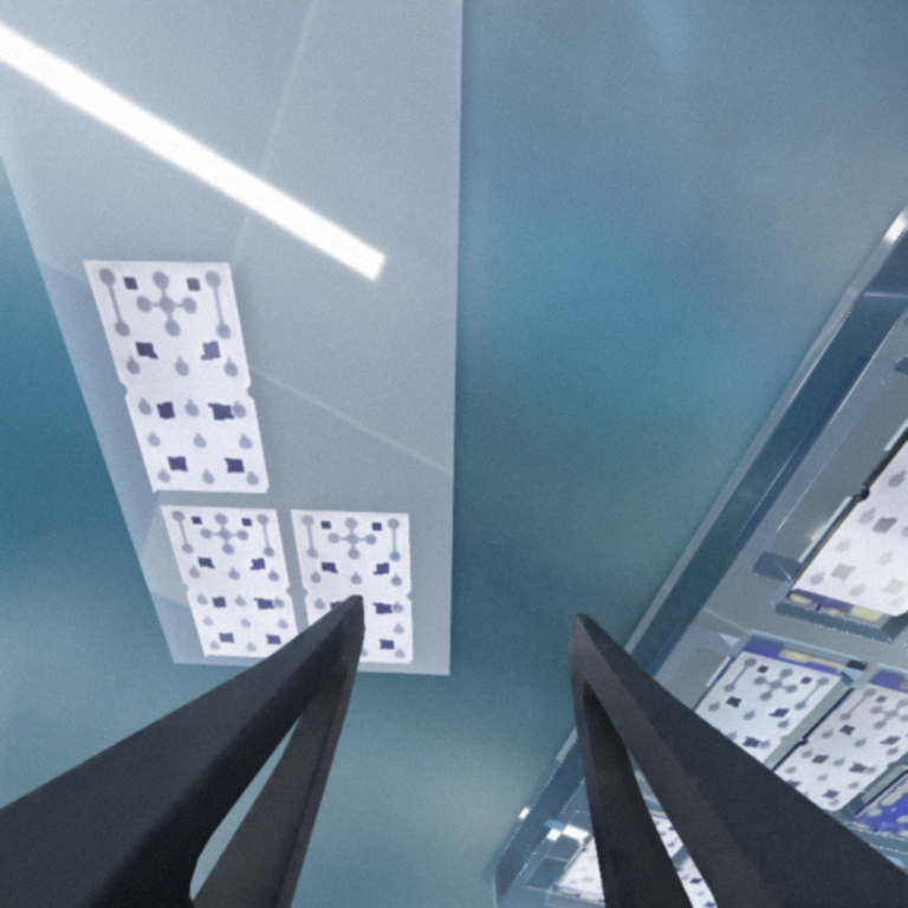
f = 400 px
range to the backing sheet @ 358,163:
4.3 in.
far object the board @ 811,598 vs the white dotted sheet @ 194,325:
The board.
